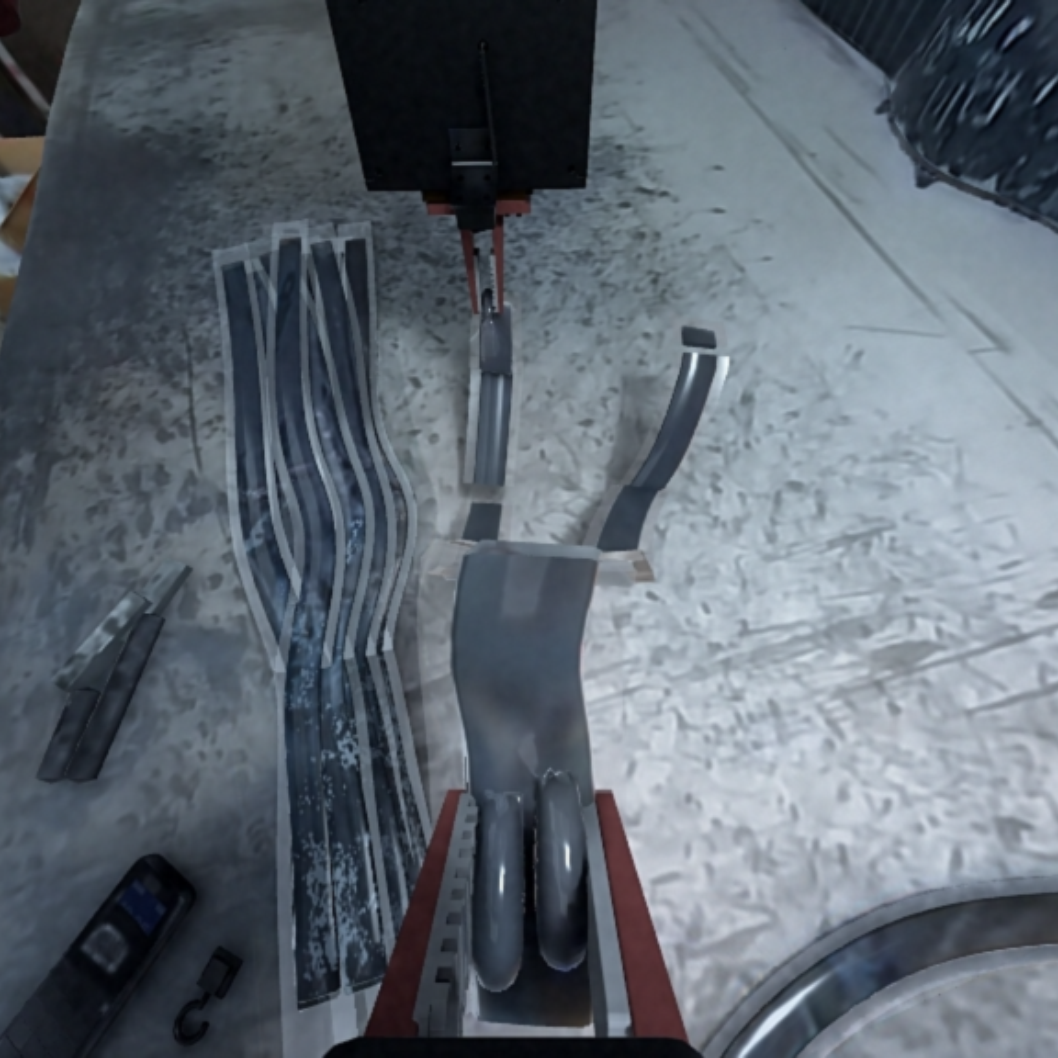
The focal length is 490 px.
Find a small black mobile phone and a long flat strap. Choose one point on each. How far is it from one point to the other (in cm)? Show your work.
Small black mobile phone: pixel (144, 934), depth ≈ 29.3 cm
Long flat strap: pixel (320, 241), depth ≈ 58.9 cm
Offset in the image plane ≈ 58.8 cm
Depth offset = 58.9 − 29.3 = 29.6 cm
Distance = √(offset in the image plane² + depth offset²) = √(58.8² + 29.6²) = 65.8 cm
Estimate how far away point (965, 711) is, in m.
0.36
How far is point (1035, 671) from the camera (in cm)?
37.1
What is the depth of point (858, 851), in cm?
32.3
